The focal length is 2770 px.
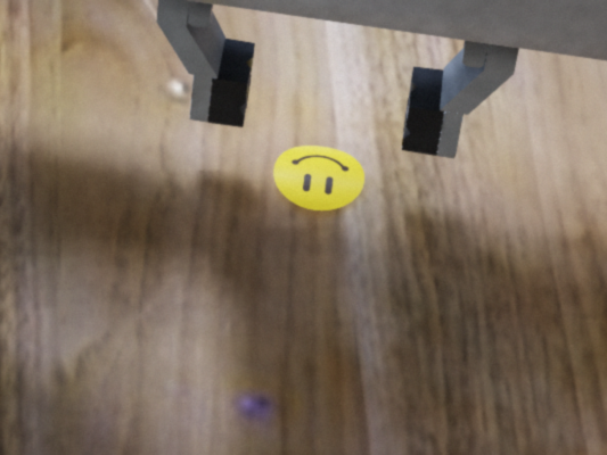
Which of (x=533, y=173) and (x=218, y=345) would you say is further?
(x=533, y=173)

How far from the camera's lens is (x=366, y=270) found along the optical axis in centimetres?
74.1

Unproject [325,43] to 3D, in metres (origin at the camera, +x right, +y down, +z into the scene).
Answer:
(0.006, -0.054, 0.810)

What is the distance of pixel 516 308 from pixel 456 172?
0.055 metres

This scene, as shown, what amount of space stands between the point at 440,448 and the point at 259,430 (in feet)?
0.150

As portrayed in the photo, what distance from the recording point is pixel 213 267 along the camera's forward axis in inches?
28.96

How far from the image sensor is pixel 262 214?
0.753m

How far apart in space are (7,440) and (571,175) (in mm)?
188

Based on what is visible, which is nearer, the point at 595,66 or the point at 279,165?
the point at 279,165

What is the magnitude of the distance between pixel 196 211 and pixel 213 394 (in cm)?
6.9

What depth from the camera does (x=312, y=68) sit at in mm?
801

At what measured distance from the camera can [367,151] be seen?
77.7 centimetres

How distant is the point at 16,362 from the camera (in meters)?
0.703

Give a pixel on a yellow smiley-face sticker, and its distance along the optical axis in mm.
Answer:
[318,190], 761 mm

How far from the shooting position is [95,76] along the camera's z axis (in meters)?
0.789

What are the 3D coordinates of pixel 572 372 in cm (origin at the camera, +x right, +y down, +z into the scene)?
(7.0, 3.8, 72.0)

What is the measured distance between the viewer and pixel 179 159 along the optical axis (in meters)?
0.766

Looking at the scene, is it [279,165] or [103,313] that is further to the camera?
[279,165]
